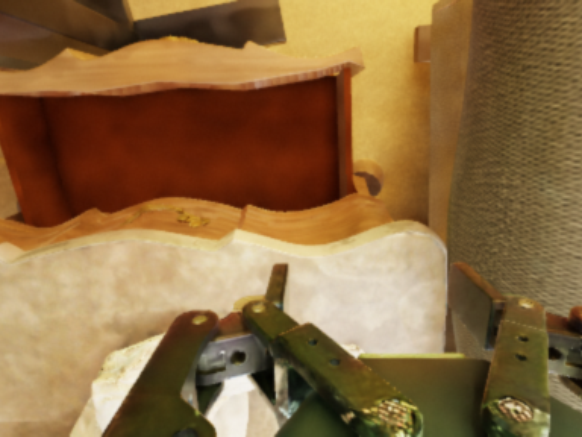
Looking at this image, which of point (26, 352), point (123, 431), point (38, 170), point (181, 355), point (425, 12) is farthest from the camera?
point (425, 12)

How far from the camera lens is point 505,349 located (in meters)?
0.08

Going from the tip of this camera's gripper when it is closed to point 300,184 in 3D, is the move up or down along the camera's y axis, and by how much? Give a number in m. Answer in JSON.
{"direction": "up", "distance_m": 0.076}

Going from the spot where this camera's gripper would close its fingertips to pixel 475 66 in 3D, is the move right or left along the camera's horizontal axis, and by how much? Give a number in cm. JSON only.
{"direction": "right", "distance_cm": 8.5}

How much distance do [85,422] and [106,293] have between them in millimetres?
111

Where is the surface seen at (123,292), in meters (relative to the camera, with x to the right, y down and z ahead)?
(-0.133, 0.059, 0.281)

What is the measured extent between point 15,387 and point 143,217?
0.18 meters

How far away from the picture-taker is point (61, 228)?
377 millimetres

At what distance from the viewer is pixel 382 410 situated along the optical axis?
0.217ft

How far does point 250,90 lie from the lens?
446 mm

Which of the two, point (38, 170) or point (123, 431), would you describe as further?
point (38, 170)

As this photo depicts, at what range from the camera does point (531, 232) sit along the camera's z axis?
17.8 centimetres

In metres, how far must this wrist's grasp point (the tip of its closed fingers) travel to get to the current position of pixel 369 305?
0.13

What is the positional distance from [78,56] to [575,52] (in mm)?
428

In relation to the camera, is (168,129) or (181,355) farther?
(168,129)

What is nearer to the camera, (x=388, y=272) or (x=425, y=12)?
(x=388, y=272)

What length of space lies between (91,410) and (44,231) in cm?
19.6

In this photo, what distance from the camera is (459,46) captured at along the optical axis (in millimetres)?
563

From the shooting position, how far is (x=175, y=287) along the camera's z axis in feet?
0.92

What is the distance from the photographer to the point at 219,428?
316 mm

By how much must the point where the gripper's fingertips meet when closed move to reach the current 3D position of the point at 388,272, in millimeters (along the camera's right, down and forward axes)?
(44, 17, 107)

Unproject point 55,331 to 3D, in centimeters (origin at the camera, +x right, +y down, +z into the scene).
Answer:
(-19.2, 9.3, 29.2)

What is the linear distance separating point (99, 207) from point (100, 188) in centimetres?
2.7

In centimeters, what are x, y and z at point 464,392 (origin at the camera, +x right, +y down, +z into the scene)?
(4.2, 4.1, 7.7)

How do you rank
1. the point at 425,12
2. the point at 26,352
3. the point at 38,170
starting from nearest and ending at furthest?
the point at 26,352
the point at 38,170
the point at 425,12

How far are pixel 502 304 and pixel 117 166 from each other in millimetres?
488

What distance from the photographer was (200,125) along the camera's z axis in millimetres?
461
